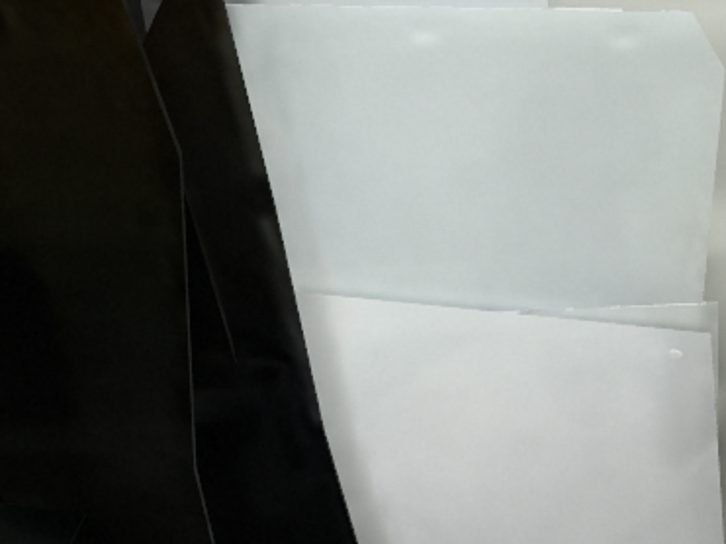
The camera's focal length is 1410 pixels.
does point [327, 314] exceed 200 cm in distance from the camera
no
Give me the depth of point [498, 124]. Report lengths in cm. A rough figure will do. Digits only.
116
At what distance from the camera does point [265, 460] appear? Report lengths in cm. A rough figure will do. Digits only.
142
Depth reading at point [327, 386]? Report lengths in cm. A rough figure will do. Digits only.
143
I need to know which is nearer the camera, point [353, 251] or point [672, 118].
point [672, 118]
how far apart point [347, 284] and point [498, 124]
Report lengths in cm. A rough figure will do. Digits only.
26
